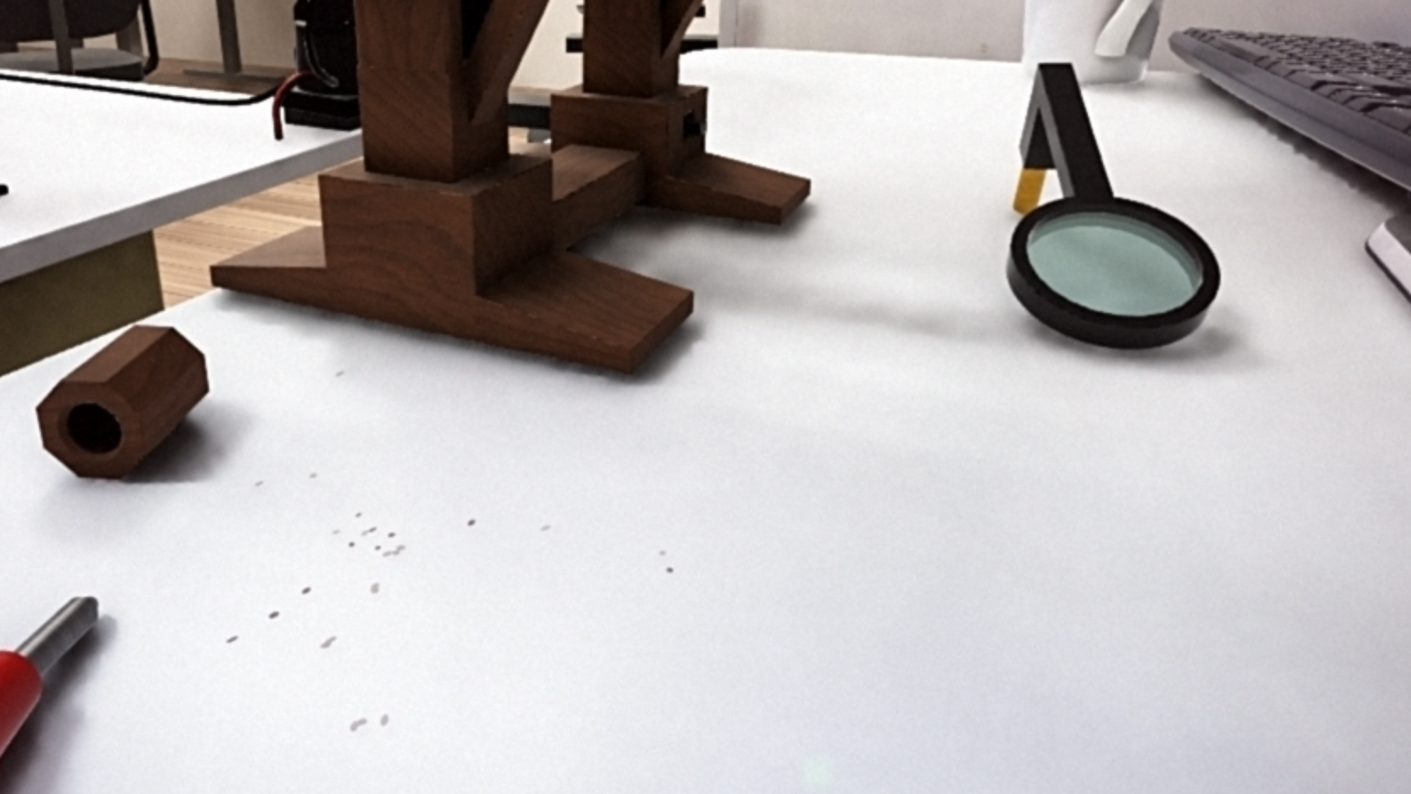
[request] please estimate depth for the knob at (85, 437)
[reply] roughly 187 millimetres
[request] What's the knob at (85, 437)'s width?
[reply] roughly 20 millimetres
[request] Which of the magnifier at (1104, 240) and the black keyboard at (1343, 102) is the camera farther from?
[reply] the black keyboard
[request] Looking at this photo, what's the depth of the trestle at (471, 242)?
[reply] roughly 231 millimetres
